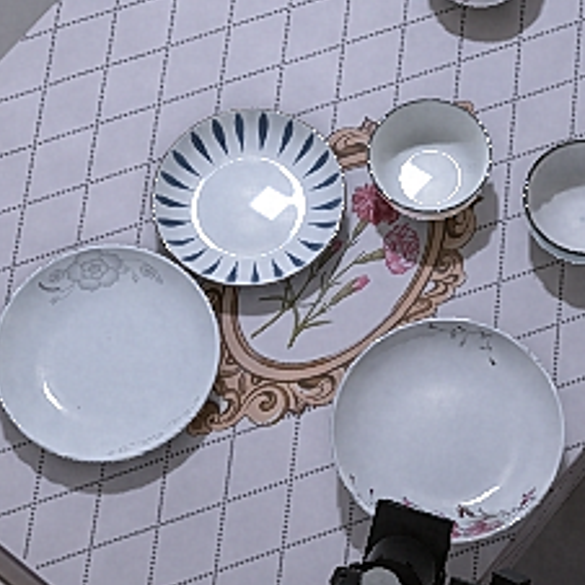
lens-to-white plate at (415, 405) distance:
1.64 m.
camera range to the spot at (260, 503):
1.65 m.
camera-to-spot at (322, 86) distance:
1.79 m.
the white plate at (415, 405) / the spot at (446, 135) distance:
0.28 m.
